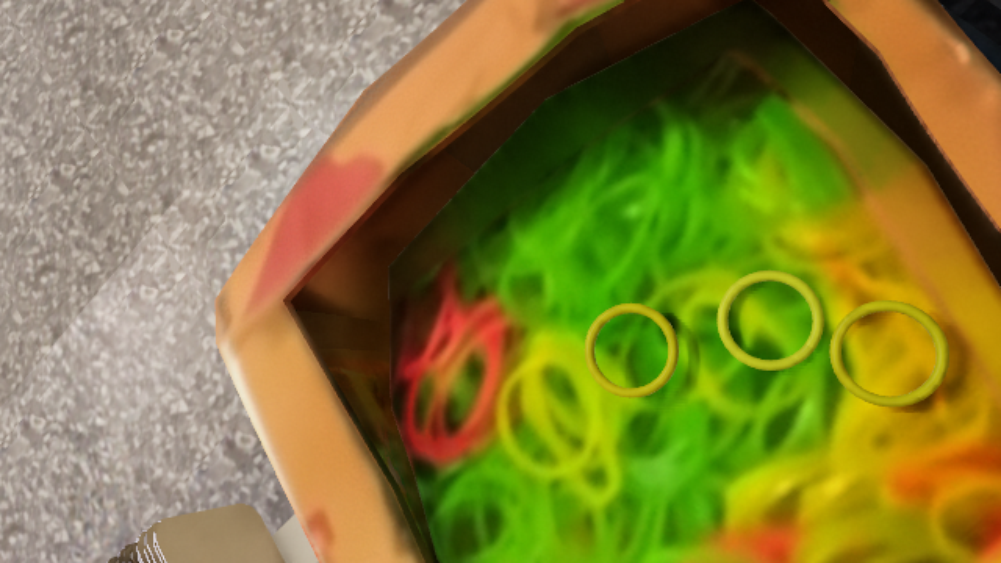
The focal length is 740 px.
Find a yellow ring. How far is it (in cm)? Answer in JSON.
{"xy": [657, 380], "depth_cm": 14.6}
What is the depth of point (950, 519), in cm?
12.8
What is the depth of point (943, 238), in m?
0.14
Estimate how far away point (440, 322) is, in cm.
17.3
